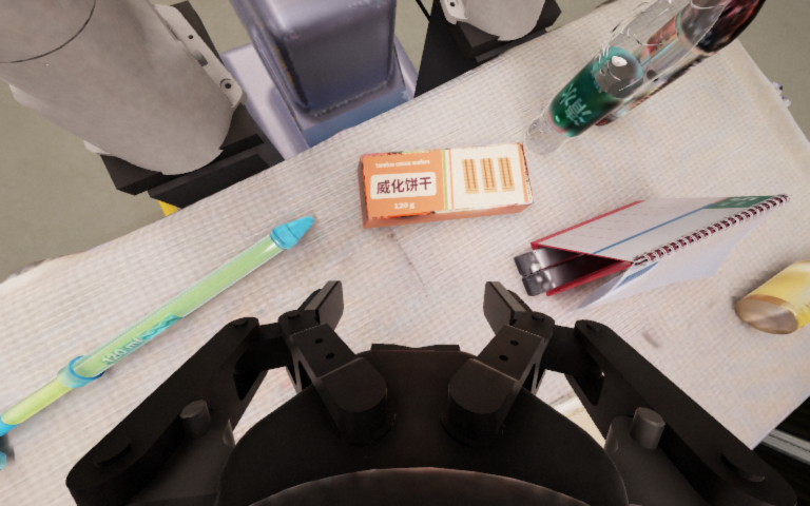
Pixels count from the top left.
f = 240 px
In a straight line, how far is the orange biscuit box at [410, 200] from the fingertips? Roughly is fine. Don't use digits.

seven inches

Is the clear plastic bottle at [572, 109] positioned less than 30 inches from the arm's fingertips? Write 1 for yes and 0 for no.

1

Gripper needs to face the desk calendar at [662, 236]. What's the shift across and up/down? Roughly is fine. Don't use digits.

right ten inches / up zero inches

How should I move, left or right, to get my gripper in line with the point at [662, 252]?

right

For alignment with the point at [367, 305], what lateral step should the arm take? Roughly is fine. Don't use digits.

left two inches

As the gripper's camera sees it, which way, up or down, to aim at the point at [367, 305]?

down

